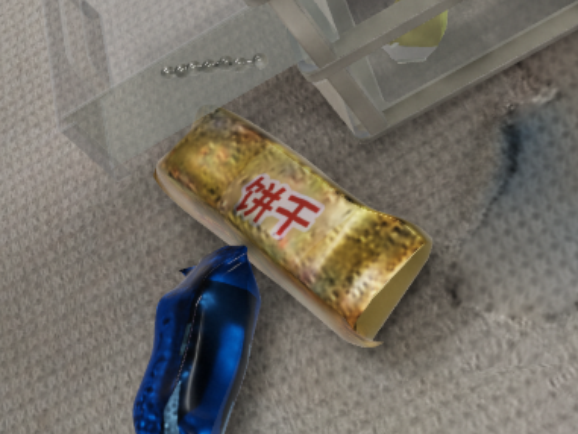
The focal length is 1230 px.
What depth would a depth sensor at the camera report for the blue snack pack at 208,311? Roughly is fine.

62cm

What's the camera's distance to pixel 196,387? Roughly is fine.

61cm

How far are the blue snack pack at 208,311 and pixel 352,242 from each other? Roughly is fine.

9cm

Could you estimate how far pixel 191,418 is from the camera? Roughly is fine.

60cm

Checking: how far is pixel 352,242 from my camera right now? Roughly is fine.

59cm

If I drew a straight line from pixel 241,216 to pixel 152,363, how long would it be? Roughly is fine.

9cm

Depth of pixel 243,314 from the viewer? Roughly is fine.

63cm

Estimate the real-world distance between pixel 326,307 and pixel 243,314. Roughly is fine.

6cm

